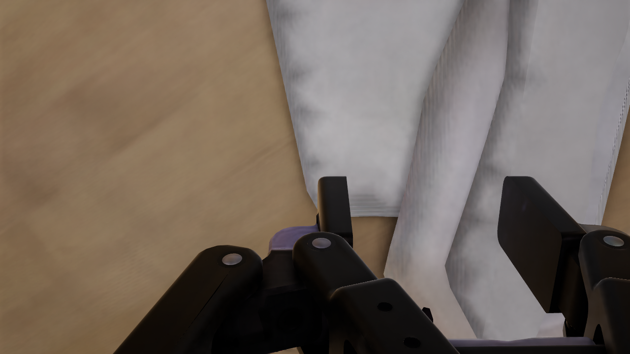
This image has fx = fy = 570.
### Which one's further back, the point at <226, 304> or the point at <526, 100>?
The point at <526, 100>

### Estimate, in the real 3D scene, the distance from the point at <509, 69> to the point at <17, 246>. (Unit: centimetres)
~18.6cm

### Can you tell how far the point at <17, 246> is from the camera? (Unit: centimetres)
~21.6cm

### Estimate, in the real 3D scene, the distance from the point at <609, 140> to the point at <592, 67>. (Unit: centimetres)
~2.7cm

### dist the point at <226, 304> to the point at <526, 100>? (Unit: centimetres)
~12.4cm

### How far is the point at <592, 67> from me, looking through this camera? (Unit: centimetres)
~18.1cm

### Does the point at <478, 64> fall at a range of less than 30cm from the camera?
Yes

